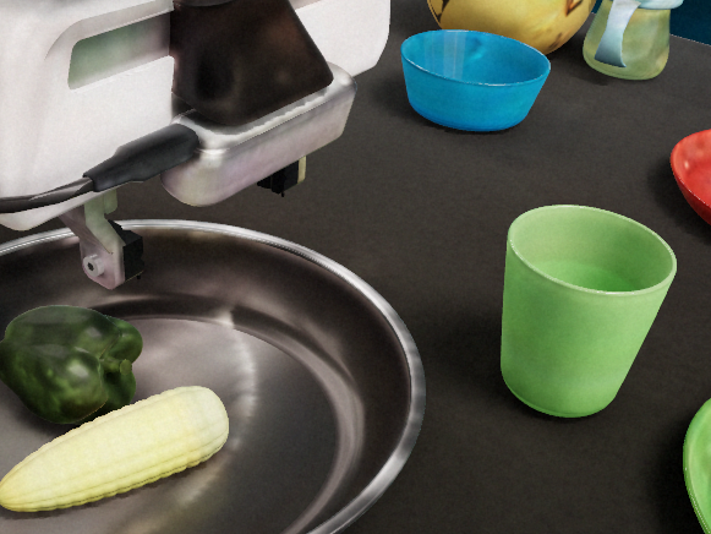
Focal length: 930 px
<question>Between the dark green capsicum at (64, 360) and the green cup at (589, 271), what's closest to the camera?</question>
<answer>the dark green capsicum</answer>
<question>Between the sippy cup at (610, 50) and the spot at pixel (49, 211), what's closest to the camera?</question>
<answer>the spot at pixel (49, 211)</answer>
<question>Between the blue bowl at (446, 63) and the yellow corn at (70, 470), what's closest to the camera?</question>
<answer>the yellow corn</answer>
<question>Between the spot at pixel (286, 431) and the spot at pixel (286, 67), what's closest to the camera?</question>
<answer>the spot at pixel (286, 67)</answer>
